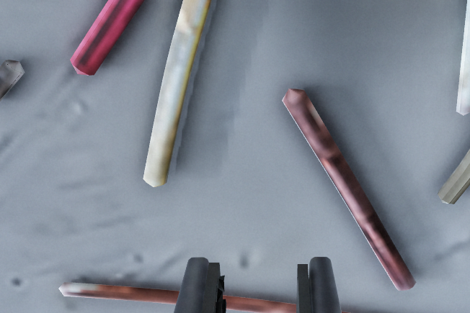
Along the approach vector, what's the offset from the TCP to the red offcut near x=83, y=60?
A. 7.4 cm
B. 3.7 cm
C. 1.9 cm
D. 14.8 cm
B
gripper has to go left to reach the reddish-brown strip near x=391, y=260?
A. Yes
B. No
B
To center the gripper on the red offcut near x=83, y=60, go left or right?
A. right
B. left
B
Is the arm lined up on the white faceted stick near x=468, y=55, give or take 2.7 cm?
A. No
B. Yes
A
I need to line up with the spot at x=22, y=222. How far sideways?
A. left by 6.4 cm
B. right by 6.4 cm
A
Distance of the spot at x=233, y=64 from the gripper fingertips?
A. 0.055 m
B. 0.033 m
A
